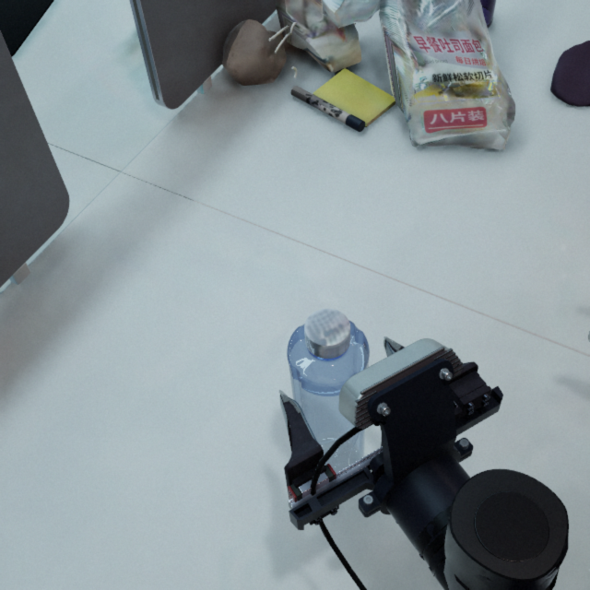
### What's the range from the camera to the marker at (359, 123)?
[a] 161 cm [b] 99 cm [c] 261 cm [d] 424 cm
[b]

### What distance separates the brown rounded bag at (255, 64) from the marker at (359, 123)?
[a] 18 cm [b] 9 cm
[a]

### How far does point (497, 111) lie from the point of view of this shot?
[a] 94 cm [b] 47 cm [c] 186 cm
[a]

